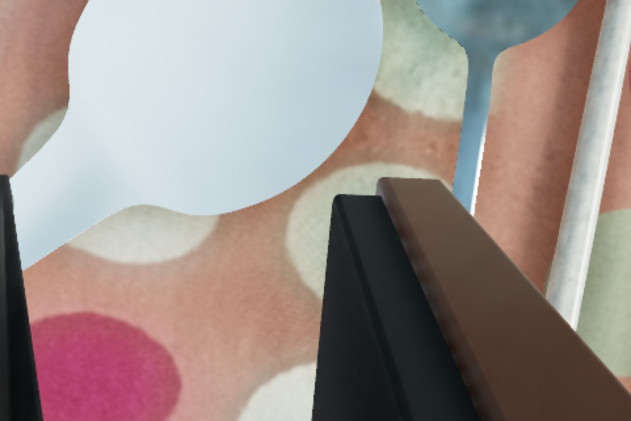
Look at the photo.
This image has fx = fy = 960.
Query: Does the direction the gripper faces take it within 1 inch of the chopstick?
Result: no
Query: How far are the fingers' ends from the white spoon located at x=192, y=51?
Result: 5.5 inches
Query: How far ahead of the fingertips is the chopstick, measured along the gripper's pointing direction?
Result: 5.2 inches
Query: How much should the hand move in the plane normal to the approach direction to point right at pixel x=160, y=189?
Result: left 0.4 inches; down 1.2 inches
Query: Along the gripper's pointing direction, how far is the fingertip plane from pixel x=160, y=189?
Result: 4.9 inches
